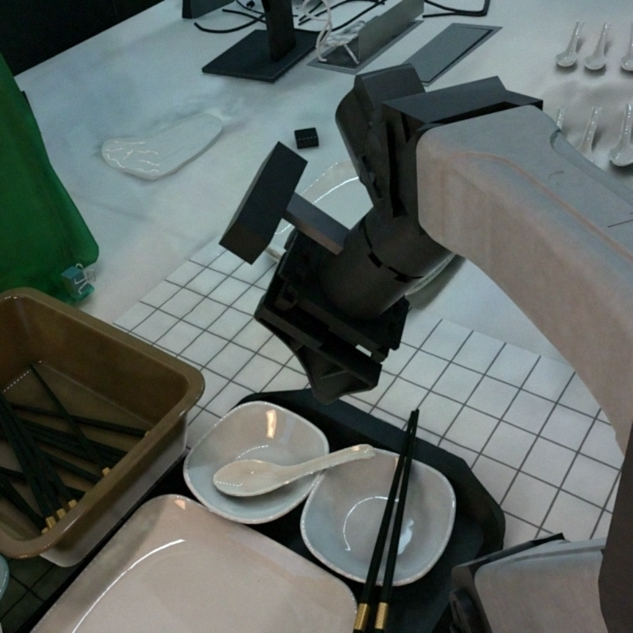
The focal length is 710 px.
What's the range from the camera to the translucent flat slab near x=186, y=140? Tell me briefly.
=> 118.6 centimetres from the camera.
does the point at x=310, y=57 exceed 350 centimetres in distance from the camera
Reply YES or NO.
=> NO
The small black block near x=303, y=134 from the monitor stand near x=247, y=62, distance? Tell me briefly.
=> Straight line: 33.4 centimetres.
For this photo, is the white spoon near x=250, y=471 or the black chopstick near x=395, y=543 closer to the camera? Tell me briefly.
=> The black chopstick.
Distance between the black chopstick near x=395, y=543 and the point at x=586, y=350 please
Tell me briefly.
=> Straight line: 38.3 centimetres.
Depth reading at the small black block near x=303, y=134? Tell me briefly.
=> About 115.3 centimetres.
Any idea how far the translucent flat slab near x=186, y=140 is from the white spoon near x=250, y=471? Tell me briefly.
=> It comes to 68.2 centimetres.
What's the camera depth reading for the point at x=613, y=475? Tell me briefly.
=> I'd say 66.5 centimetres.
